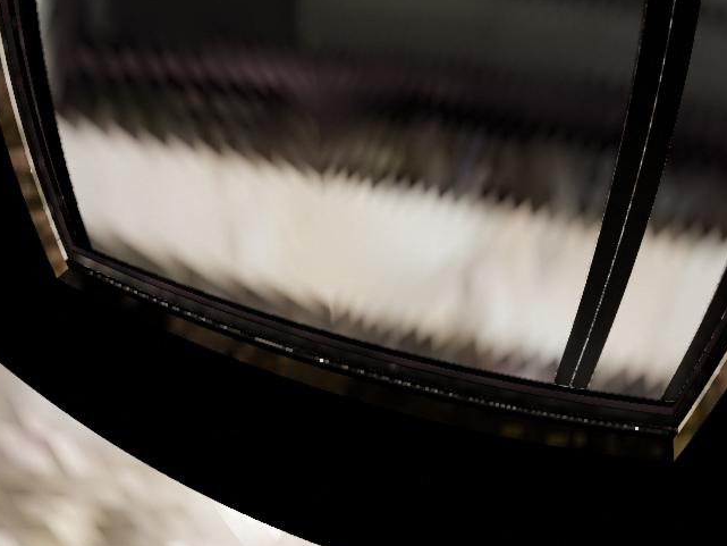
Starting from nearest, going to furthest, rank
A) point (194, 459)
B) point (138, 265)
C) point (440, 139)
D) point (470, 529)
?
point (440, 139)
point (138, 265)
point (470, 529)
point (194, 459)

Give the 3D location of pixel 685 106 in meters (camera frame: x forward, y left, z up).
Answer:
(0.399, -0.312, 0.151)

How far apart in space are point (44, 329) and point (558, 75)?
142.0 cm

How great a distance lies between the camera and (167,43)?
1.923 feet

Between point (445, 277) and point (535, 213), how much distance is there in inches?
6.01

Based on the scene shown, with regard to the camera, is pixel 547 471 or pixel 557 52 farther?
pixel 547 471

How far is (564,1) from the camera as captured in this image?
388 millimetres

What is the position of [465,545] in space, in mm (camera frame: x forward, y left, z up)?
(1044, -212, -638)

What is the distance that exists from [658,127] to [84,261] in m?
1.061

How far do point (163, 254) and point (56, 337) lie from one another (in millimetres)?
673

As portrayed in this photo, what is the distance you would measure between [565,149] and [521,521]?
29.34 inches

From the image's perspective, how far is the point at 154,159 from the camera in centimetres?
72.3

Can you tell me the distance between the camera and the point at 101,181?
0.815 metres

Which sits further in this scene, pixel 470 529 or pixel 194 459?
pixel 194 459

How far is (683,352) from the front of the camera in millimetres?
575

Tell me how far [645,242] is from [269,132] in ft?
1.542

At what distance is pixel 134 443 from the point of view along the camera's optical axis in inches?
59.49

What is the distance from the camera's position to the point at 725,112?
0.384 metres

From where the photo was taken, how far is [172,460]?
4.678ft

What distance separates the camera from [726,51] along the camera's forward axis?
13.76 inches

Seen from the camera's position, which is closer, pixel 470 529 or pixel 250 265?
pixel 250 265

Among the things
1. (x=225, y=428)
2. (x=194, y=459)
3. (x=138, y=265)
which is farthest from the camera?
(x=194, y=459)

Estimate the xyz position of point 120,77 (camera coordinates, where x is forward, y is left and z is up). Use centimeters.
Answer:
(65.5, 37.0, 27.1)
